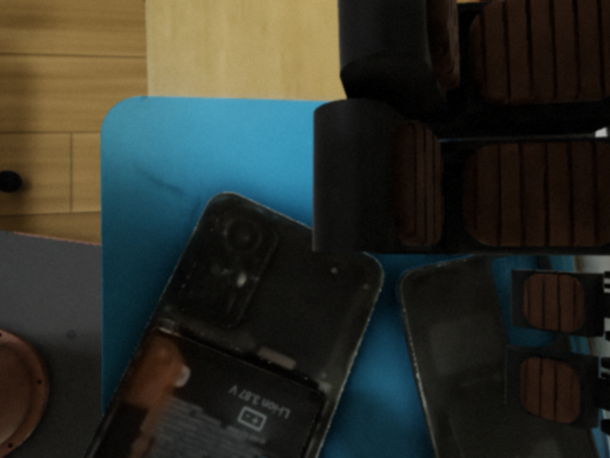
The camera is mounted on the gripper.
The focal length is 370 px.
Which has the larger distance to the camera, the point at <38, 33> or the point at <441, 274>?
the point at <38, 33>

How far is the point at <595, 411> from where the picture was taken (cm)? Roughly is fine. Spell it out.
eleven centimetres

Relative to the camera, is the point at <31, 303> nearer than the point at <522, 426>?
no

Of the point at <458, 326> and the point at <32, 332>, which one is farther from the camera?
the point at <32, 332>

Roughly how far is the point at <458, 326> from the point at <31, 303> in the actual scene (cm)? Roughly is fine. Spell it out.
sixty-three centimetres

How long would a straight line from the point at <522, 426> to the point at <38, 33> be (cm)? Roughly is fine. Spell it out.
one hundred sixteen centimetres

